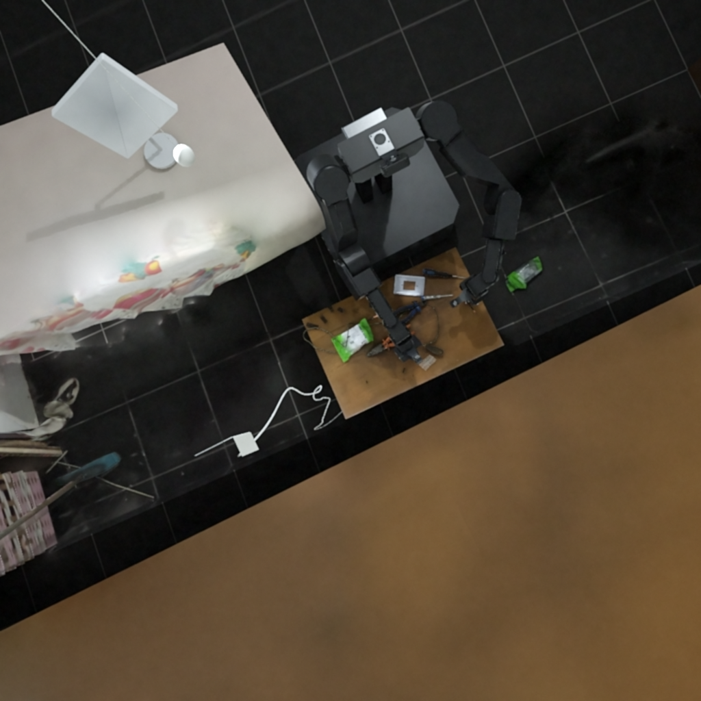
In the depth comparison of the green package at pixel x=515, y=276 and point x=189, y=121, the closer one is point x=189, y=121.
Comparing point x=93, y=463 and point x=57, y=111, the smaller distance from the camera belongs to point x=57, y=111.
The depth of point x=323, y=339 is 7.6 ft.
Taking depth into account, point x=243, y=123 and the green package at pixel x=515, y=276 are 4.6 ft apart.
Depth-wise, of point x=417, y=127 and point x=243, y=123, the nearer is point x=417, y=127.
The camera sees point x=392, y=159 at a depth of 5.9 ft.
Measured in 3D, the distance from point x=57, y=111 to point x=323, y=339 is 3.9 ft.
